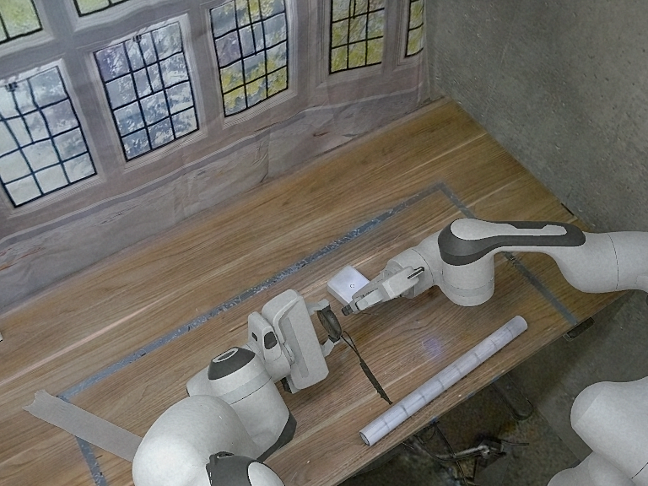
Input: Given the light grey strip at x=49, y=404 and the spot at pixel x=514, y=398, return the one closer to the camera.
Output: The light grey strip at x=49, y=404
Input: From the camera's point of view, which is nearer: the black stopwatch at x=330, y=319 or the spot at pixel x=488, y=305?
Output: The black stopwatch at x=330, y=319
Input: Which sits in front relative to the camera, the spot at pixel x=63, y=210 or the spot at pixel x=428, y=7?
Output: The spot at pixel x=63, y=210
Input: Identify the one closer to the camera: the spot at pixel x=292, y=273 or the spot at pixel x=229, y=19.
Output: The spot at pixel x=229, y=19
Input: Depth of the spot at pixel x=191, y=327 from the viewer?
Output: 1.58 m
